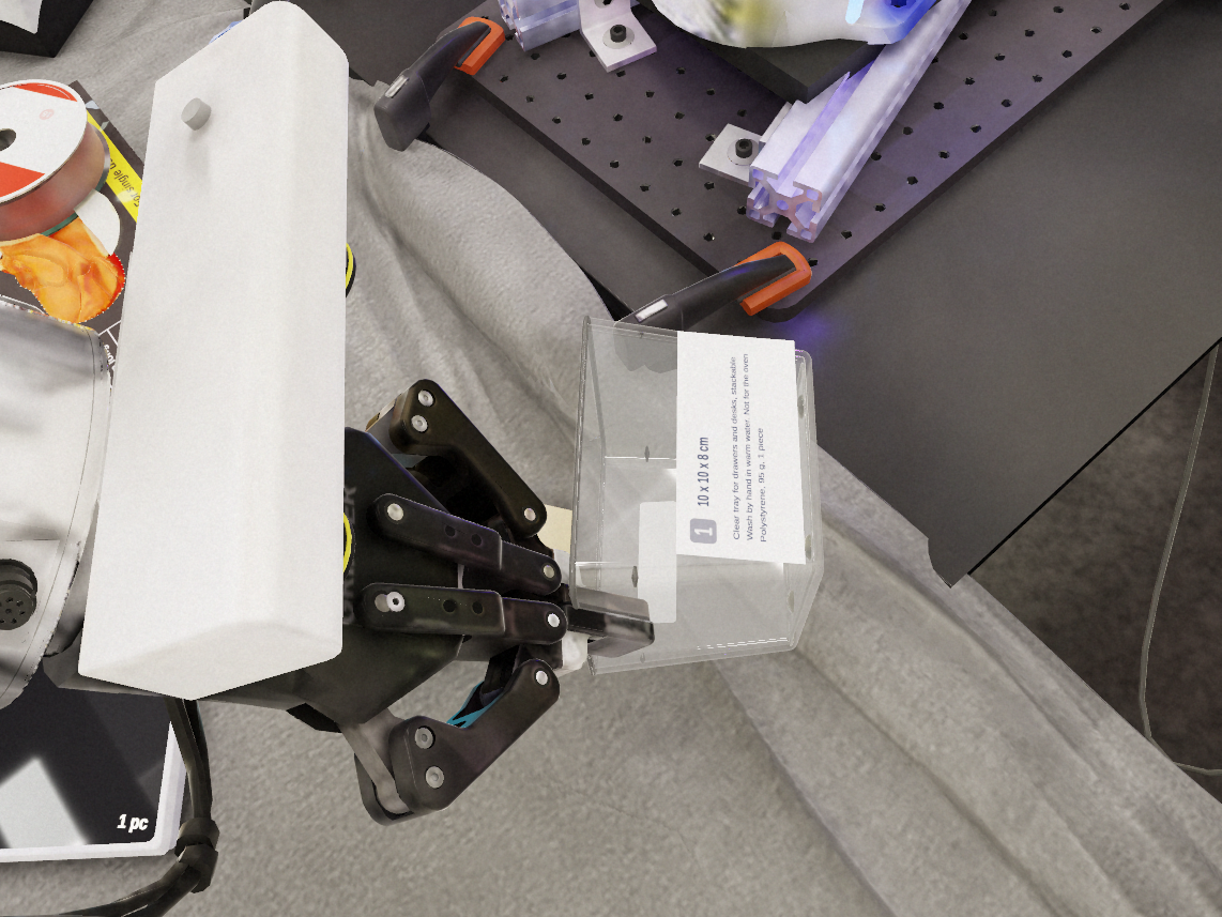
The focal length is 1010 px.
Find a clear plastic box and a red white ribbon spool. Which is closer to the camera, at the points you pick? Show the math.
Clear plastic box: at (703, 467), depth ~ 31.2 cm
Red white ribbon spool: at (35, 120), depth ~ 55.6 cm
Comparison: 31.2 < 55.6
Closer to the camera: clear plastic box
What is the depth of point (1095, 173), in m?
0.55
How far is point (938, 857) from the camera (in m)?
0.41
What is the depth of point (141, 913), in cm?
25.4
